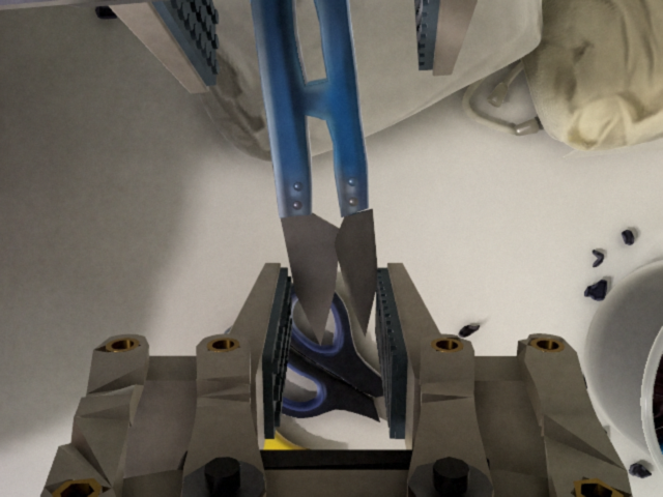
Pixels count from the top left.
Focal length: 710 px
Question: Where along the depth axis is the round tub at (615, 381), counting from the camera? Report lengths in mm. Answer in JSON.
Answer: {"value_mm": 404}

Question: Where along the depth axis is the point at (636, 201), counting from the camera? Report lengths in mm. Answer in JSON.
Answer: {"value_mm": 440}

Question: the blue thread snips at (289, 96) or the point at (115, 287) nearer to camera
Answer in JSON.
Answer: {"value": "blue thread snips at (289, 96)"}

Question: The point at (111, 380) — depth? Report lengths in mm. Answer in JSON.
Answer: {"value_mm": 120}

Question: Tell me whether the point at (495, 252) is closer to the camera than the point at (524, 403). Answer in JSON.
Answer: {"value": false}

